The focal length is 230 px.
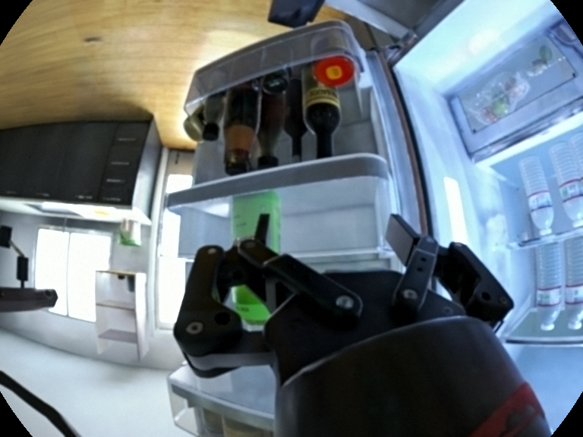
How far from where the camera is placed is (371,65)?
382mm

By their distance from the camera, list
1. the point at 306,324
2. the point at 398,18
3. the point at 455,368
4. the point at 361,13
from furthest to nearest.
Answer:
the point at 398,18, the point at 361,13, the point at 306,324, the point at 455,368

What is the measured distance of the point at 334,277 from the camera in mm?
96

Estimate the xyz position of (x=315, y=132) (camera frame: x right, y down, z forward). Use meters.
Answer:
(0.039, -0.141, 0.363)

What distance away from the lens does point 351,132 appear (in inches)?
17.19

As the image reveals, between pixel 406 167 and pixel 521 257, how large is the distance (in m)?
0.649

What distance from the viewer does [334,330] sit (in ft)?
0.226

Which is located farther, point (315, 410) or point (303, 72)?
point (303, 72)

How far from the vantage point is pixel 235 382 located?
0.285 meters

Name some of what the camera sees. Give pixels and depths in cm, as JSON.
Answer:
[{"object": "water bottle", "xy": [545, 250], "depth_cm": 27.9}]

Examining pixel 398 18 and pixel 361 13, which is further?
pixel 398 18

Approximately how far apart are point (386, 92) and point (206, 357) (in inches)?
17.75

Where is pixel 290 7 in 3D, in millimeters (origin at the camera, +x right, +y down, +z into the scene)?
(-2, -401, 315)

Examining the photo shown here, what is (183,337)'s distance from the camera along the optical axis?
0.201 ft

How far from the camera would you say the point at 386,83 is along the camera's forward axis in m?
0.363

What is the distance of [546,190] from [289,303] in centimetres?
64.7

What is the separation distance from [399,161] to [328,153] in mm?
113

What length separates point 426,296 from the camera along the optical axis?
82mm
